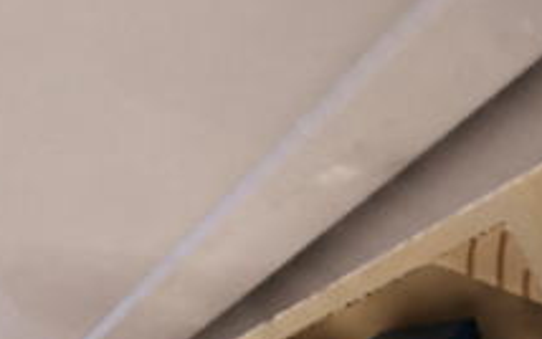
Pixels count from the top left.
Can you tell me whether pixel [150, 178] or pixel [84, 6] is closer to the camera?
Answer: Pixel [84, 6]
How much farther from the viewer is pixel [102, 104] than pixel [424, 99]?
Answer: 24 mm
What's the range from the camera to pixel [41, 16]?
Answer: 144 mm
